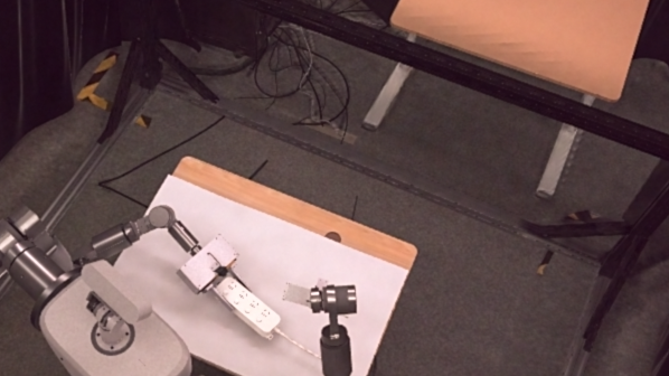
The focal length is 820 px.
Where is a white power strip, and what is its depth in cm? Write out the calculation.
Position in the image: (239, 295)
Edge pixels: (218, 282), (278, 332)
Apparent size = √((278 - 218)² + (332 - 282)²) = 78 px
Real size ≈ 22.3 cm
Distance = focal length × real size / apparent size = 820 × 22.3 / 78 = 234.4 cm
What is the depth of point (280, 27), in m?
3.78
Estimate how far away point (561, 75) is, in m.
2.75
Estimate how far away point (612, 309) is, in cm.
311.1
